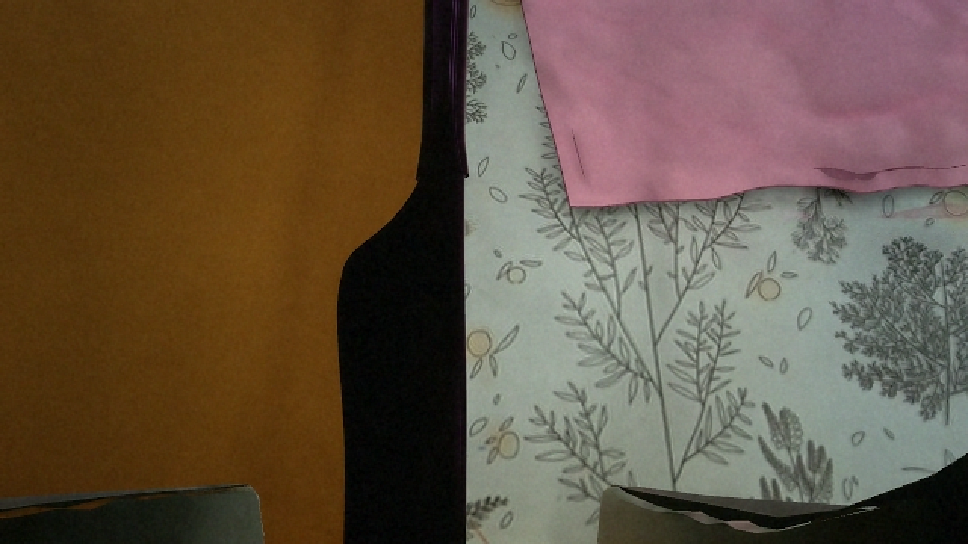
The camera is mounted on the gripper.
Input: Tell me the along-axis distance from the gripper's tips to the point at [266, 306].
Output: 14.2 cm
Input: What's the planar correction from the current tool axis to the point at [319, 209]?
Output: 4.9 cm to the left and 4.1 cm down
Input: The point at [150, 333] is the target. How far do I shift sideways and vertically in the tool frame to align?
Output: 10.1 cm to the left and 7.0 cm down
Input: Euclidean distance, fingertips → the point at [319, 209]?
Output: 18.0 cm
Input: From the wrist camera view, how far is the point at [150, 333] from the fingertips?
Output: 18.3 cm
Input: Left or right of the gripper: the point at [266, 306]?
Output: left
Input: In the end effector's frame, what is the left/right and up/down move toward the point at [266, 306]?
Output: 6.4 cm to the left and 6.3 cm down
